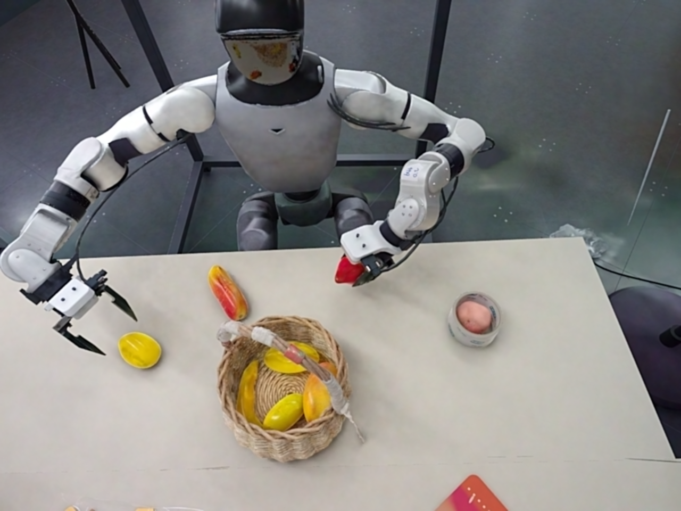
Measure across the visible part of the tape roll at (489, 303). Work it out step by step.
Real size ~ 9.7 cm
Edges: (465, 345), (485, 293)
Size in the image = sqrt((485 - 465)**2 + (345 - 293)**2) = 56 px
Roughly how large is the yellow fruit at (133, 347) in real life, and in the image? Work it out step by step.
Real size ~ 7.2 cm
Edges: (119, 340), (157, 359)
Size in the image = sqrt((157 - 119)**2 + (359 - 340)**2) = 42 px
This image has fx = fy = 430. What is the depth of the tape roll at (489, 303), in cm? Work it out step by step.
Depth = focal length * real size / size in the image = 430 * 9.7 / 56 = 74.5 cm
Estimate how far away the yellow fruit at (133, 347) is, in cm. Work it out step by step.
Depth = focal length * real size / size in the image = 430 * 7.2 / 42 = 73.7 cm
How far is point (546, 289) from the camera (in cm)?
81.2
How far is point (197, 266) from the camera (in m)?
0.871
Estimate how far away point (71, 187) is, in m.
0.670
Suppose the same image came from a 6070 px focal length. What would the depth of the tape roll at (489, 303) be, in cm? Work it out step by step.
Depth = focal length * real size / size in the image = 6070 * 9.7 / 56 = 1051.4 cm
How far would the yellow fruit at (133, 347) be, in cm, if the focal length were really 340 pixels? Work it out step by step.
Depth = focal length * real size / size in the image = 340 * 7.2 / 42 = 58.3 cm
